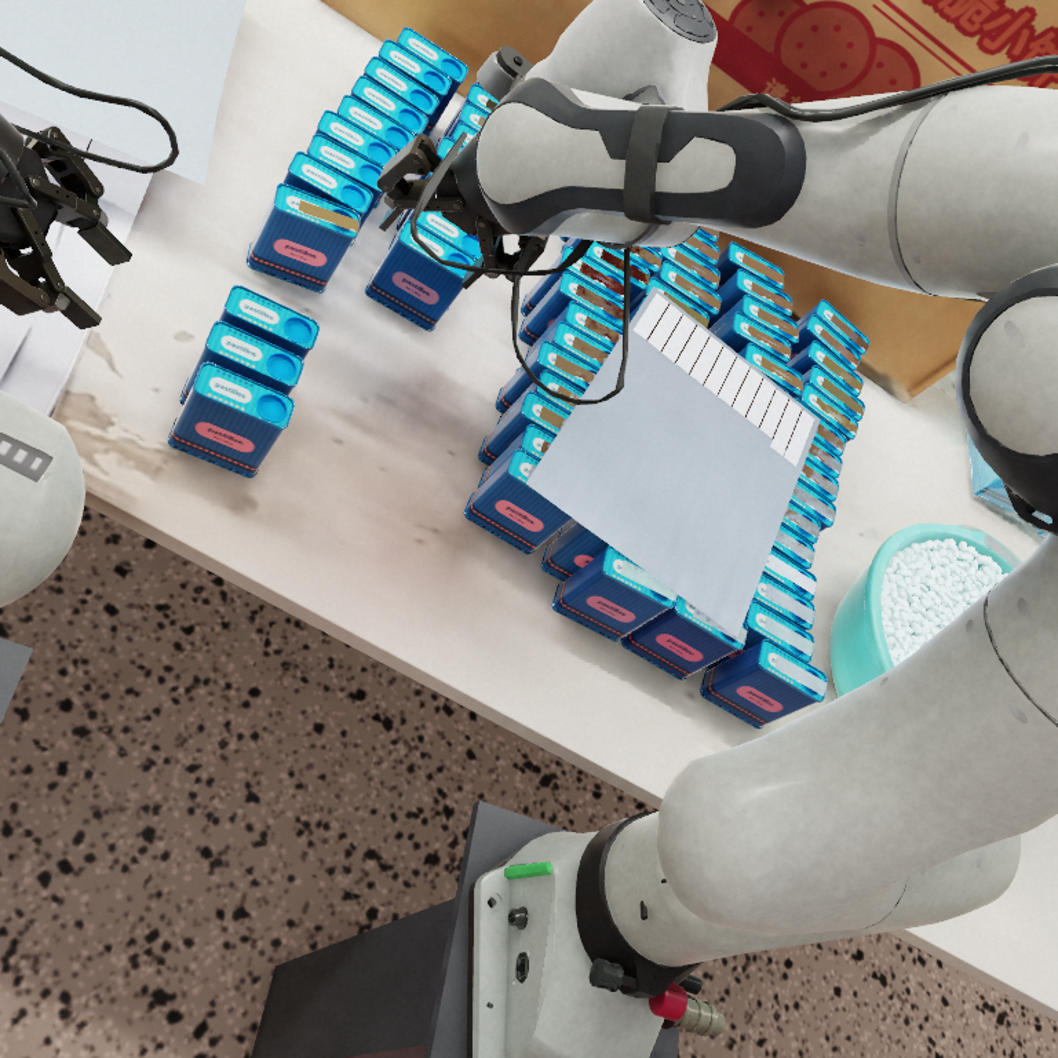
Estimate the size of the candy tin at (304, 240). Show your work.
True size: about 8.3 cm
Opposite edges: (261, 223), (344, 256)
Size in the image = sqrt((344 - 261)^2 + (256 - 223)^2) = 89 px
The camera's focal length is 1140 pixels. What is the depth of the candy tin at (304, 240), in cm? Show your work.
Distance from the camera = focal length * true size / size in the image = 1140 * 8.3 / 89 = 106.3 cm
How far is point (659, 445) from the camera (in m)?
1.151
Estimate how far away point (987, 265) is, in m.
0.572
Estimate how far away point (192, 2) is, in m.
1.129
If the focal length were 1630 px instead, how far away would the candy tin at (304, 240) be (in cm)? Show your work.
Distance from the camera = focal length * true size / size in the image = 1630 * 8.3 / 89 = 152.0 cm
